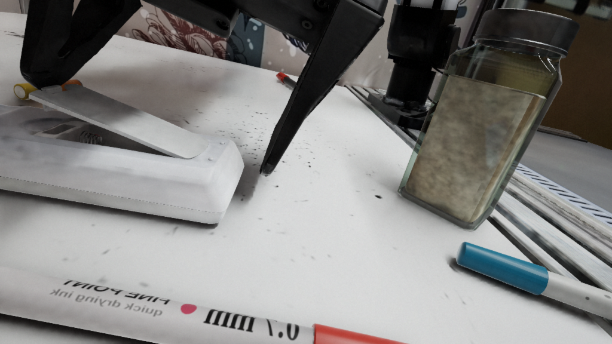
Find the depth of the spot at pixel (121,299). Looks like 3 in.
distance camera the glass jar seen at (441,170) Looks like 7 in.
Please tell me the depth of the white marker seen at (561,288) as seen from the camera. The depth is 5 in.
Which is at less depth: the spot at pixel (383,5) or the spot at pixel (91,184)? The spot at pixel (91,184).
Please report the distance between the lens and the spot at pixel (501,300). Close to 5 in.
